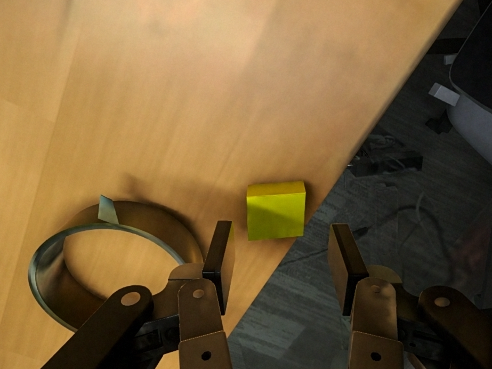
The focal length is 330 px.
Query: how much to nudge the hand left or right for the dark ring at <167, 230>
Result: 5.9 cm left
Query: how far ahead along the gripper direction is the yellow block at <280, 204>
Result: approximately 1.5 cm
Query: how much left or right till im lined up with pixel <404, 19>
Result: 5.3 cm right
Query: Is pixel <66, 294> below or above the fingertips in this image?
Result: below
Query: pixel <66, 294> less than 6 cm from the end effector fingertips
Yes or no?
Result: no
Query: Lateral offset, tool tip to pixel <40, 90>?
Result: 11.2 cm left
